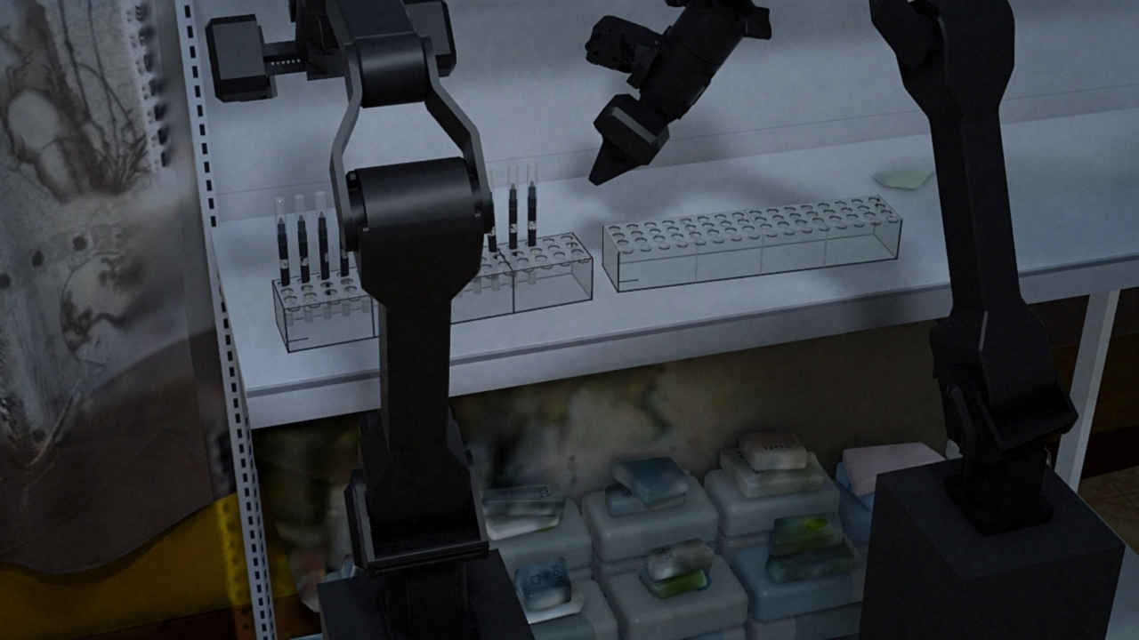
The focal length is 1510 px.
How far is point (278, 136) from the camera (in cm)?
160.9
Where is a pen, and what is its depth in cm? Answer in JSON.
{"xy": [529, 200], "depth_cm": 146.4}
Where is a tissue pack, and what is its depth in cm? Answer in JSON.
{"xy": [508, 527], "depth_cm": 186.6}
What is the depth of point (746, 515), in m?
1.939
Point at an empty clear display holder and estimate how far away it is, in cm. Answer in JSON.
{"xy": [737, 254], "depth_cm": 151.6}
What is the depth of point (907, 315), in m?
1.521
